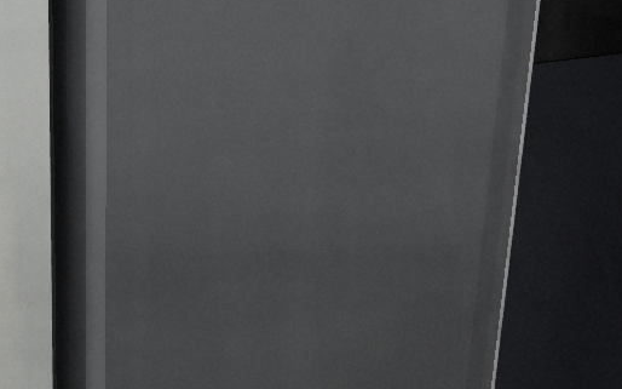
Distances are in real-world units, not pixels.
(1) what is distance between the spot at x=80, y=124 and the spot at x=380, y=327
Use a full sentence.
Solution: Measured point to point, the spot at x=80, y=124 and the spot at x=380, y=327 are 0.024 metres apart.
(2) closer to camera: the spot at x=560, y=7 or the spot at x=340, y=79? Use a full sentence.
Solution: Comparing the spot at x=560, y=7 with the spot at x=340, y=79, the nearer to the camera is the spot at x=340, y=79.
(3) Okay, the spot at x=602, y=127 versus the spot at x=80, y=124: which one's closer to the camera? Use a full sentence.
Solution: Looking at the spot at x=602, y=127 and the spot at x=80, y=124, the camera sits closer to the spot at x=80, y=124.
